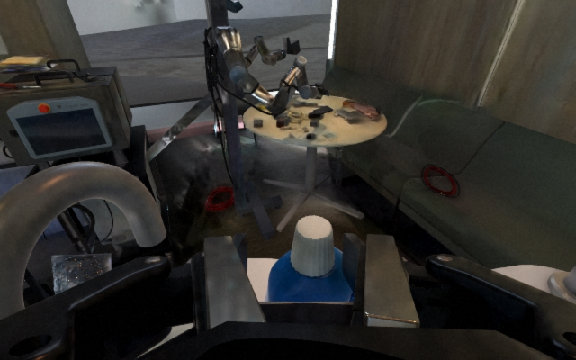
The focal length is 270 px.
Pixel <56, 114> and pixel <124, 330>: which of them is farther from the lens? Reply in plain English.
Answer:
Of pixel <56, 114> and pixel <124, 330>, the one sitting further away is pixel <56, 114>.
What's the camera's distance to pixel <130, 192>, in centimeters? Roughly is fine. Reply in plain English.
Answer:
The depth of pixel <130, 192> is 16 cm.
Compute the depth of pixel <324, 288> in camera coordinates. [centimeters] Roughly is fine. Reply in plain English.
Answer:
The z-distance from the camera to pixel <324, 288> is 14 cm.
Could you estimate how far pixel <446, 223> is from the camera, in centimeters? Roughly is fine. Reply in plain English.
Answer:
The camera sees pixel <446, 223> at a depth of 145 cm.
